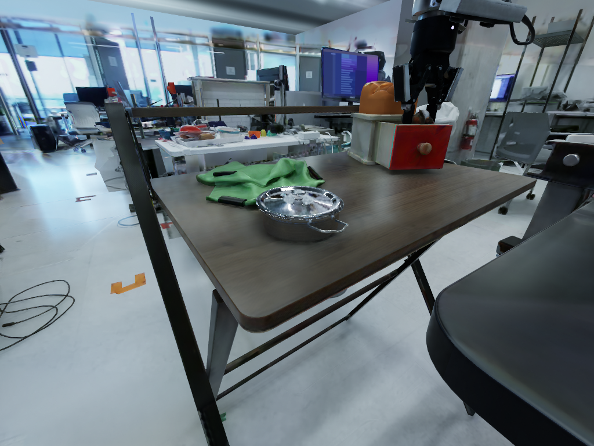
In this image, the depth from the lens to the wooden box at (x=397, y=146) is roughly 19.8 inches.
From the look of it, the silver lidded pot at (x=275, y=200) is 11.8 inches from the camera.
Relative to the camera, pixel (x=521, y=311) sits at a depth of 3.7 inches.
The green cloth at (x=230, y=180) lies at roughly 17.1 inches from the camera.
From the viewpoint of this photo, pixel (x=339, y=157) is 27.9 inches away.
